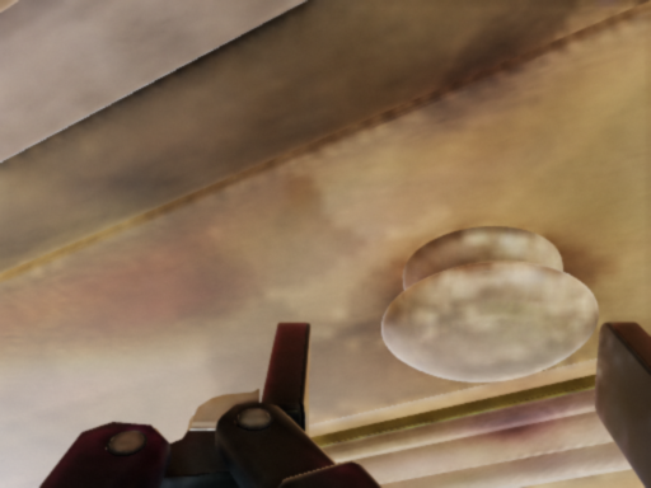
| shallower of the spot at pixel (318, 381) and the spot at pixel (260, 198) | spot at pixel (260, 198) |
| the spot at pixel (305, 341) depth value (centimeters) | 15 |
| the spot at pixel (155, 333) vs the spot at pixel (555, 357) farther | spot at pixel (155, 333) |
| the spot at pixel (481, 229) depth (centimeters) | 15 |
